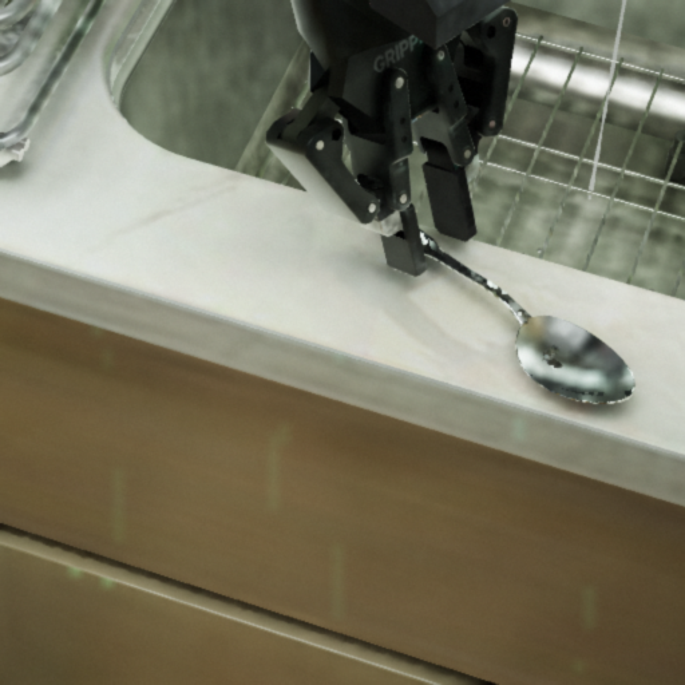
Question: Tell me how far it is between the spot at 273,484 and the metal spoon at pixel 566,361.
1) 13.7 in
2) 7.4 in
Answer: 2)

Question: what depth is the spot at 228,237 at
1) 44.2 in
2) 83.0 in
Answer: 1)

Question: How far does the sink rack at pixel 672,169 lie from the point of view of this shot?
1) 57.9 in
2) 184.2 in
3) 32.5 in
4) 103.3 in
Answer: 1)

Question: What distance is the metal spoon at pixel 566,361 from the camera at?
1) 19.7 in
2) 42.5 in
3) 91.4 in
4) 196.7 in
Answer: 2)

